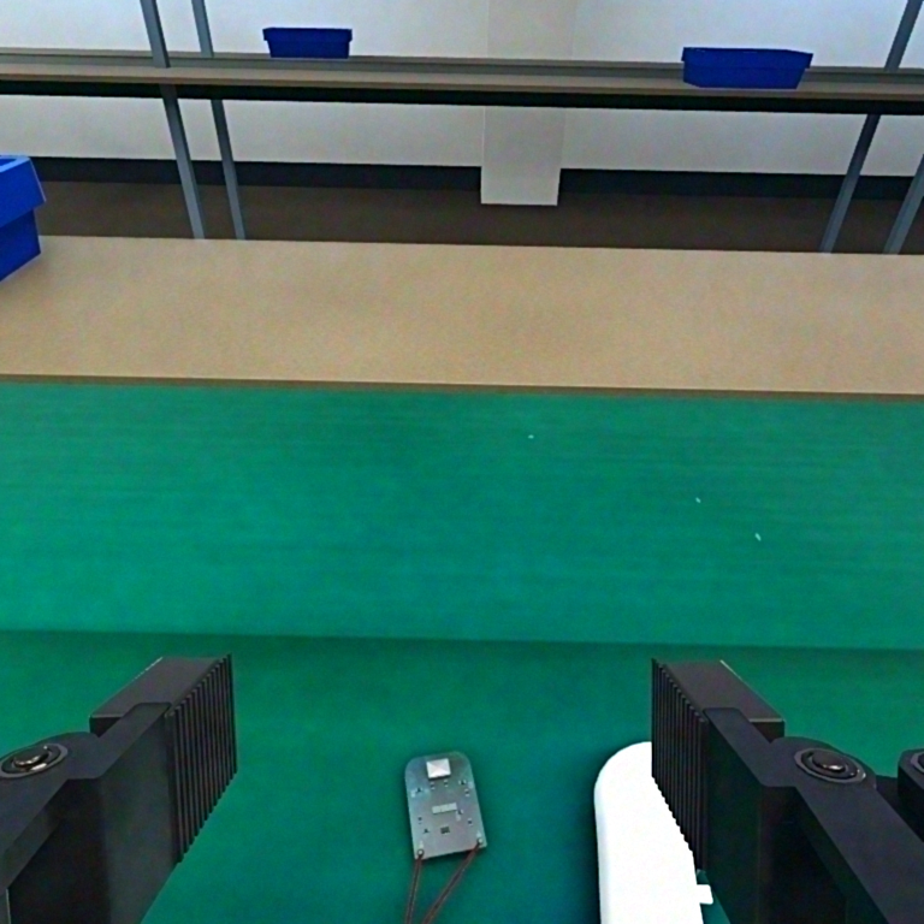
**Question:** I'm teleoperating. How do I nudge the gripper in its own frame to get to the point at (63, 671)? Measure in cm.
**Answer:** Using the gripper's own axes, the move from the fingertips to the point at (63, 671) is 16.8 cm to the left, 7.2 cm down and 17.7 cm forward.

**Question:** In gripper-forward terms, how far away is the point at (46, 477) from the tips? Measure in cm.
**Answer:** The axial distance from the jaws to the point at (46, 477) is 29.0 cm.

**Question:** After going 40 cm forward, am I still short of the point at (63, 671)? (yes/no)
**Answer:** no

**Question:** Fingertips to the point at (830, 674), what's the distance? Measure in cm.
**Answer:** From the fingertips, the distance to the point at (830, 674) comes to 25.7 cm.

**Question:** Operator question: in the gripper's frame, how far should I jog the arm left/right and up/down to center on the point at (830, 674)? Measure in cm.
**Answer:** Aligning the claw with the point at (830, 674) in the end effector's frame takes 16.4 cm to the right and 7.5 cm down.

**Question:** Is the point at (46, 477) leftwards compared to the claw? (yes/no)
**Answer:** yes

